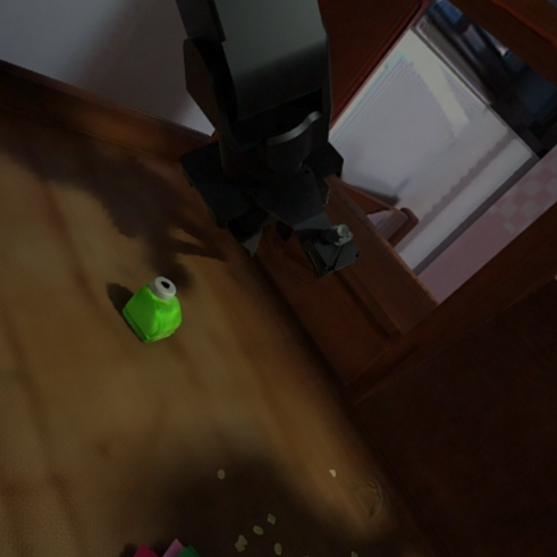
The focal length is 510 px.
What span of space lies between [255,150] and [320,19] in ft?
0.263

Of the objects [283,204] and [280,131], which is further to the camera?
[283,204]

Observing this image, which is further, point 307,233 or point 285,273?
point 285,273

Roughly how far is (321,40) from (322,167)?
96mm

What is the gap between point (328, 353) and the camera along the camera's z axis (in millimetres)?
440

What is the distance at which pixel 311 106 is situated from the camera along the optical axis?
324 millimetres

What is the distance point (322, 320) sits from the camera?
446mm

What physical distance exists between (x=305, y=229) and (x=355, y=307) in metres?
0.116

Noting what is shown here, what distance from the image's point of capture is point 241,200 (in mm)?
349

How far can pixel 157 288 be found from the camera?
0.313 meters

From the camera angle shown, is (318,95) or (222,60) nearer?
(222,60)

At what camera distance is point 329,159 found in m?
0.369

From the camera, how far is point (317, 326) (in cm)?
45.0

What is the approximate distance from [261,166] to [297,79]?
0.062 m

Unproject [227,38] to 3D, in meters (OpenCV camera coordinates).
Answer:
(-0.025, -0.119, 0.263)

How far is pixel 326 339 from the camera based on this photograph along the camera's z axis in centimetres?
44.3

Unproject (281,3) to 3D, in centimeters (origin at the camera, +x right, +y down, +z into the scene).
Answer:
(0.2, -13.8, 26.9)
